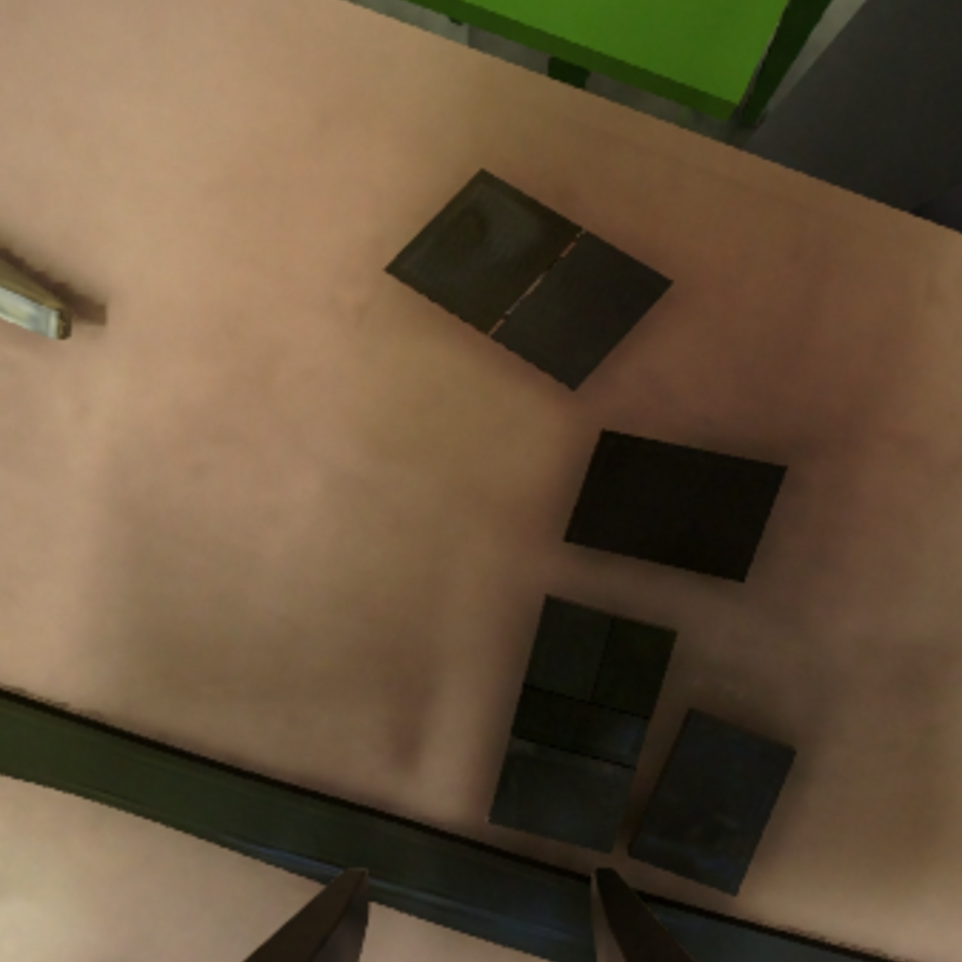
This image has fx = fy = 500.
**Question:** What side-to-side motion aligns the claw with the black rectangular tile at (x=626, y=289)? A rough figure will do. Tell me briefly.
**Answer:** 3 cm right or so.

**Question:** Project the fingertip-to-black rectangular tile at (x=626, y=289) vector onto the approach axis: how long is it? A rough figure will do. Tell me briefly.
**Answer:** About 2 cm, forward only.

